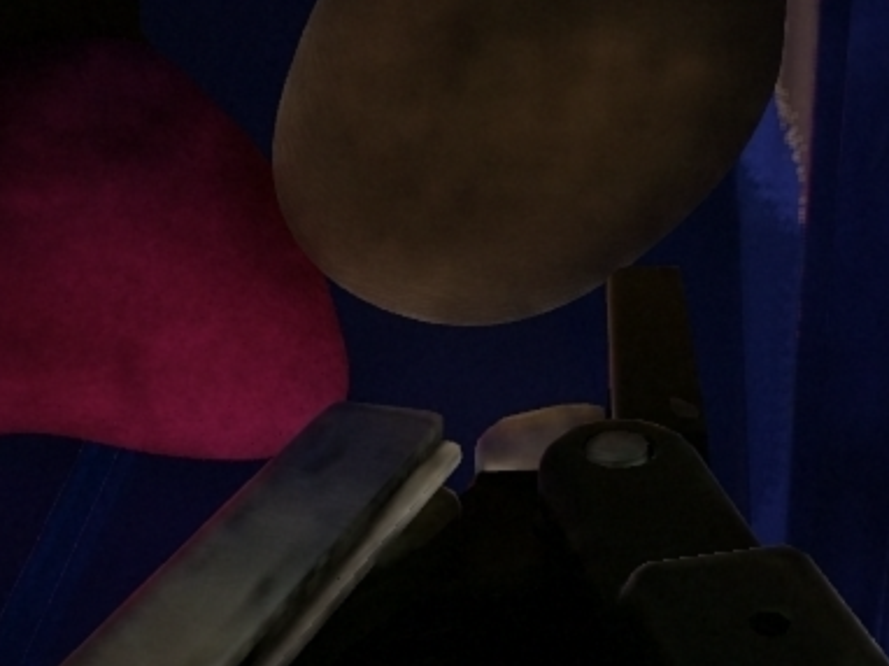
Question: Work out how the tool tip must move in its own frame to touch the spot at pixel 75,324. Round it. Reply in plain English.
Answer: In the end effector's own frame, reaching the spot at pixel 75,324 takes a move of 10 centimeters left, 2 centimeters down and 5 centimeters forward.

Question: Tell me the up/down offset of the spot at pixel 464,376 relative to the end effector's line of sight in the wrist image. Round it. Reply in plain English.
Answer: In the tool frame, the up-or-down offset from the tool line to the spot at pixel 464,376 is 4 centimeters down.

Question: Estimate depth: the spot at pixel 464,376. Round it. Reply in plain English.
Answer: The camera's distance to the spot at pixel 464,376 comes out to 26 centimeters.

